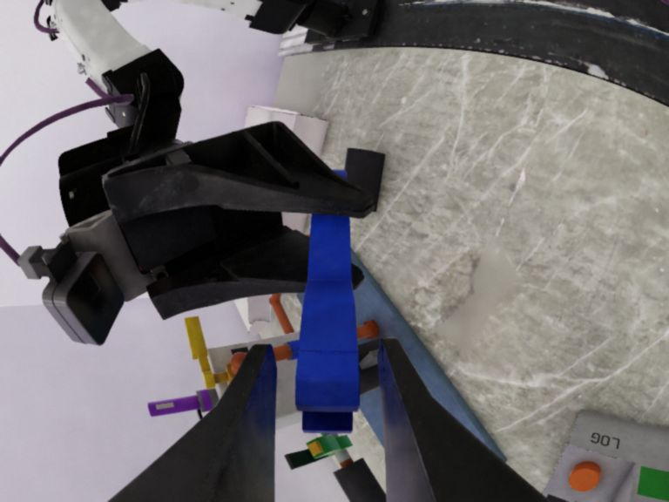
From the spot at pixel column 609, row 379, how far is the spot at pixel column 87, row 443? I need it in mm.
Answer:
783mm
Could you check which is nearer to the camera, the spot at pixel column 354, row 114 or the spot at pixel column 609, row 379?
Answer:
the spot at pixel column 609, row 379
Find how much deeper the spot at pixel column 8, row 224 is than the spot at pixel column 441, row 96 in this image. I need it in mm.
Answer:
128mm
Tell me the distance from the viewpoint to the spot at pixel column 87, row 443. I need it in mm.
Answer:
331mm
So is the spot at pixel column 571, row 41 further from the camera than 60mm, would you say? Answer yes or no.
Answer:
yes
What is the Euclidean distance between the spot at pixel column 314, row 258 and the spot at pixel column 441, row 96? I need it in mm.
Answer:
269mm
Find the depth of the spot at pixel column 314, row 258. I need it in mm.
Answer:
109mm
